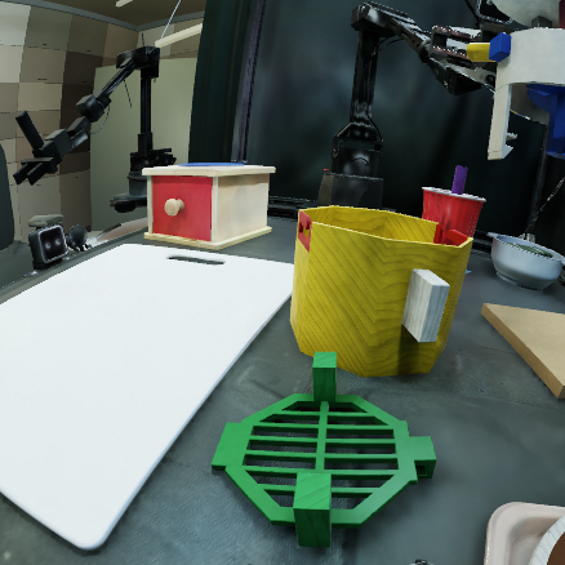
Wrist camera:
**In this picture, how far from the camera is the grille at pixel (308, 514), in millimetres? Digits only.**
100

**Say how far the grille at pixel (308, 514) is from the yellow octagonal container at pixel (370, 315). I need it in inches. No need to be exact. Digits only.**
5

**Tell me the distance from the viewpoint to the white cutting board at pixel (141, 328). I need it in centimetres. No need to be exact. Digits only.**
27

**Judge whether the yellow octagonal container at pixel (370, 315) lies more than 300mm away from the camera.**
No.

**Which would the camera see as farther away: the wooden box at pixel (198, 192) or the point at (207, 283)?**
wooden box at pixel (198, 192)

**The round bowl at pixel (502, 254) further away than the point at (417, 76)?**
No.

